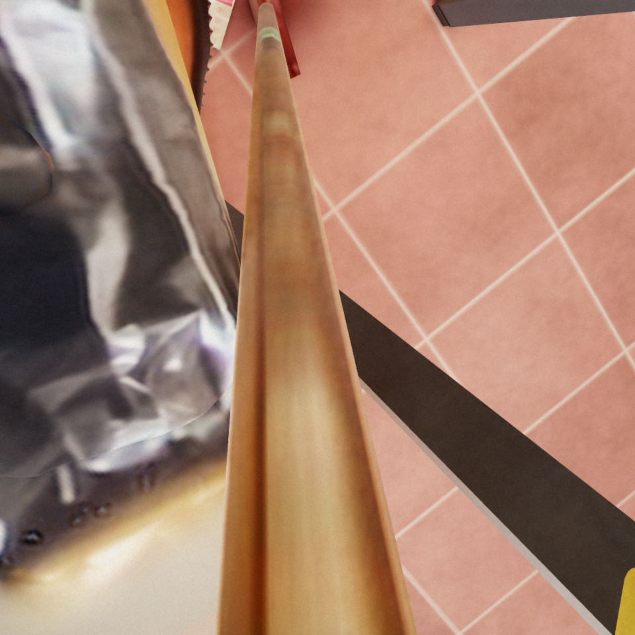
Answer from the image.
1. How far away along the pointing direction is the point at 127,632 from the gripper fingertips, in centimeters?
10.5 centimeters or so.
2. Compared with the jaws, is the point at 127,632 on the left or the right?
Left.
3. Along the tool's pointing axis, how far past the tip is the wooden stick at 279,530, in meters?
Something like 0.006 meters.
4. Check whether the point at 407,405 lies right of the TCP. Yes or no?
Yes
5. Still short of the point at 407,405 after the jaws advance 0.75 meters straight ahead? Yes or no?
No
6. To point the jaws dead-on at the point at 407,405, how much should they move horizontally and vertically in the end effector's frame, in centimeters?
You'd move 10.3 centimeters to the right and 19.5 centimeters down.
